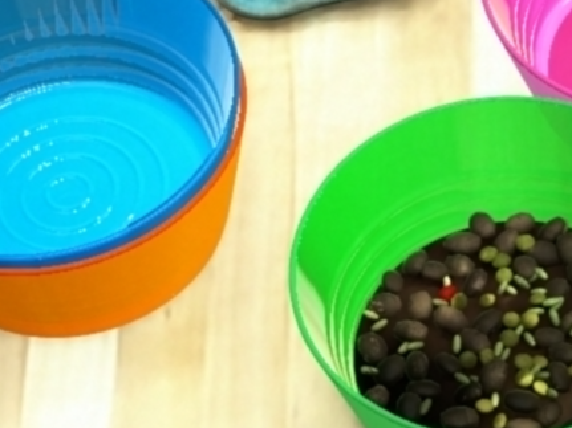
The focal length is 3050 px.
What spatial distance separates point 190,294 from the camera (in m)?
0.909

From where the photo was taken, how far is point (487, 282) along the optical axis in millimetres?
885

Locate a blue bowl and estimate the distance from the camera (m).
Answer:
(45, 73), 0.949 m

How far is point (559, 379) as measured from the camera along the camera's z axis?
0.856 meters

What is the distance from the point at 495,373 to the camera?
858mm

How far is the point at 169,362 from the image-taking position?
0.895 m

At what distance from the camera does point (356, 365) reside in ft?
2.867

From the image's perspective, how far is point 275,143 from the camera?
94.0 centimetres

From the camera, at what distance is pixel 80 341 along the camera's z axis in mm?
904

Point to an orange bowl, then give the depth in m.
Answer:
[85,293], 0.873 m
